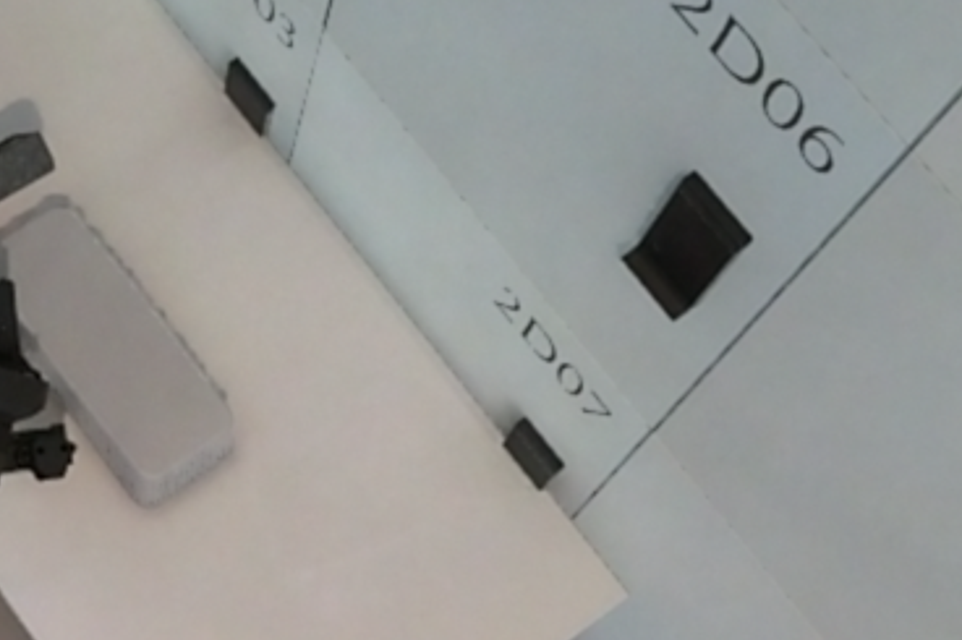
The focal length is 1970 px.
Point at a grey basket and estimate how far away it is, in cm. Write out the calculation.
Pixel: (150, 387)
Opposite edges: (13, 232), (200, 480)
Size in the image = √((200 − 13)² + (480 − 232)²) = 311 px
Actual size ≈ 24.4 cm
Distance = focal length × actual size ÷ size in the image = 1970 × 24.4 ÷ 311 = 154.6 cm
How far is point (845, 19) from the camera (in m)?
0.948
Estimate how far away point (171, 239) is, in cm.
162.6
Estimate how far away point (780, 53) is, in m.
1.006
